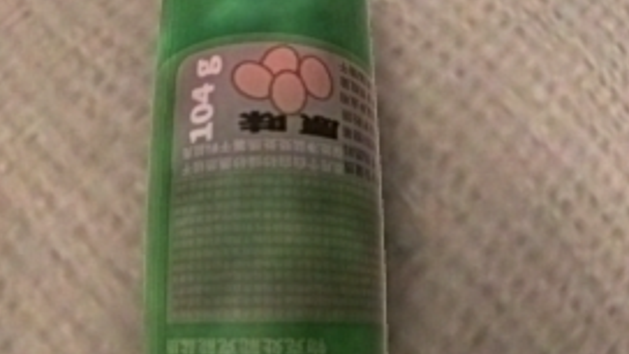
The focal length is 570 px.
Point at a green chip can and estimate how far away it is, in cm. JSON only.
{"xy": [237, 343], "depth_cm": 11.8}
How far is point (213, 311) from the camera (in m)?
0.121
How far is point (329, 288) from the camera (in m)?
0.124
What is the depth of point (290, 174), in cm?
12.5
